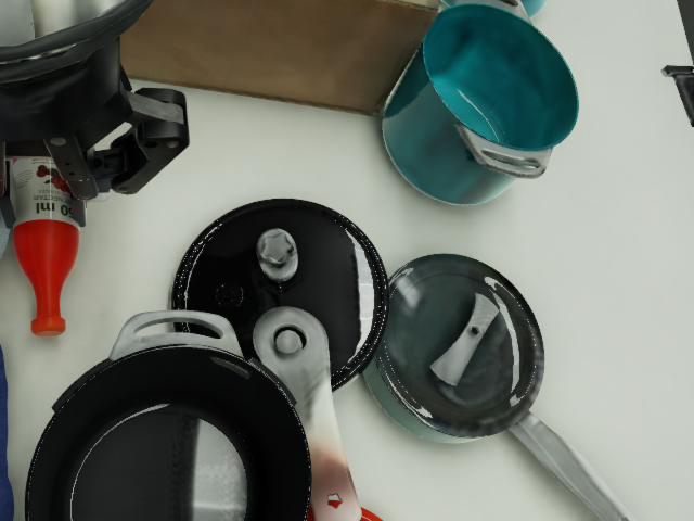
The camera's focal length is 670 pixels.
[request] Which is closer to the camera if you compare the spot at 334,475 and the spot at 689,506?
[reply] the spot at 334,475
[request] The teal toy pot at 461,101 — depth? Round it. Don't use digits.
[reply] fifty-one centimetres
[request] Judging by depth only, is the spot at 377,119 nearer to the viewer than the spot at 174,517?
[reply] no
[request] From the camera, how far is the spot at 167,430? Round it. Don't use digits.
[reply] thirty-five centimetres
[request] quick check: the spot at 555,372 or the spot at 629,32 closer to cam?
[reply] the spot at 555,372
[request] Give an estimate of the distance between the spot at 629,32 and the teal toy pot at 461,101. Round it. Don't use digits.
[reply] twenty-one centimetres
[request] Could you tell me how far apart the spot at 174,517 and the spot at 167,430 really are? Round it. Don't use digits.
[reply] four centimetres
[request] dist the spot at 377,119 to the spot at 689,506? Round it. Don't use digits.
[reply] thirty-three centimetres
